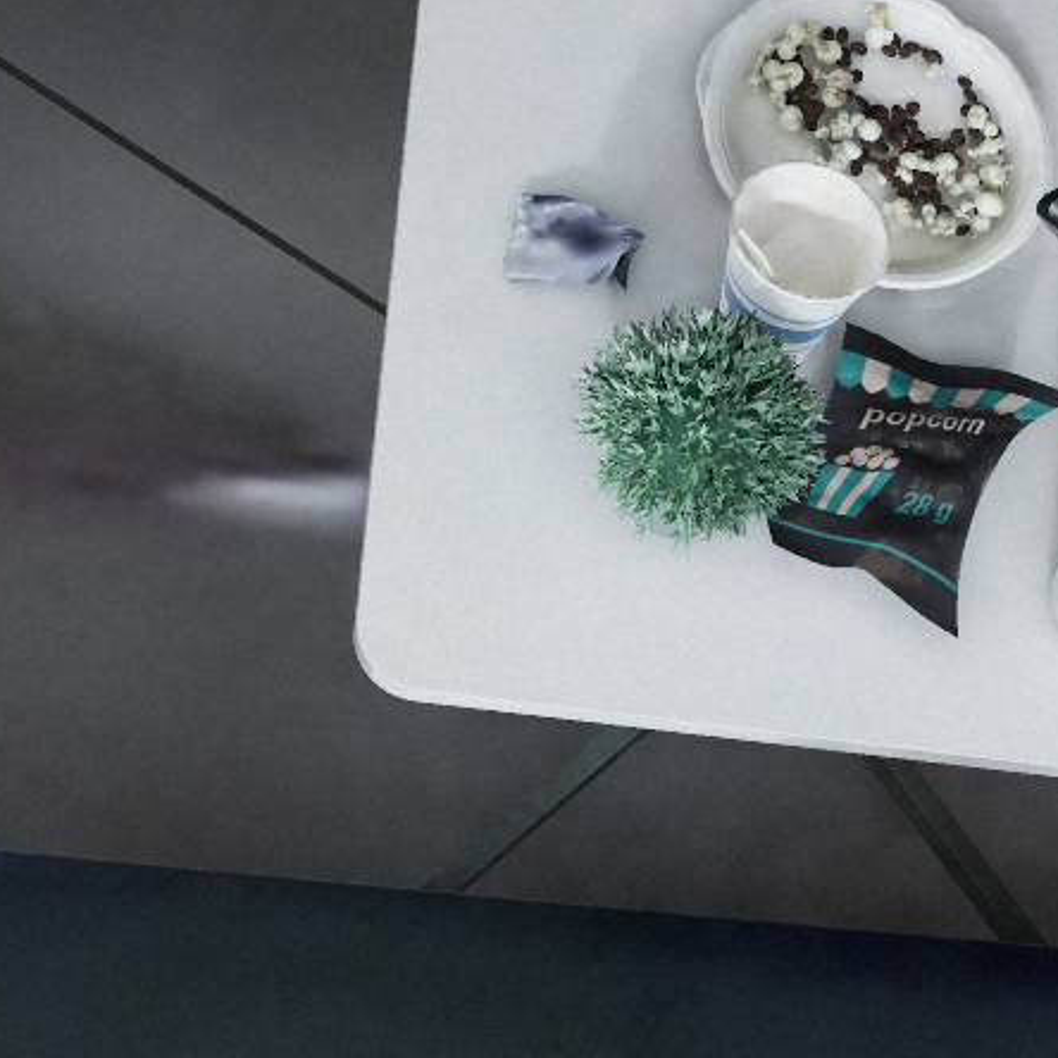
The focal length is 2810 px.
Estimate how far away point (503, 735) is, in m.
2.26
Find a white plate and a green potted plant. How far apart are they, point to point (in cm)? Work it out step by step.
White plate: pixel (918, 256), depth ≈ 168.8 cm
Green potted plant: pixel (675, 444), depth ≈ 146.3 cm
Difference across the image ≈ 16.8 cm
Depth difference = 168.8 − 146.3 = 22.5 cm
Total distance = √(difference across the image² + depth difference²) = √(16.8² + 22.5²) = 28.1 cm
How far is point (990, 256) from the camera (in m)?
1.68
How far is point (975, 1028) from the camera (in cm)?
171.6
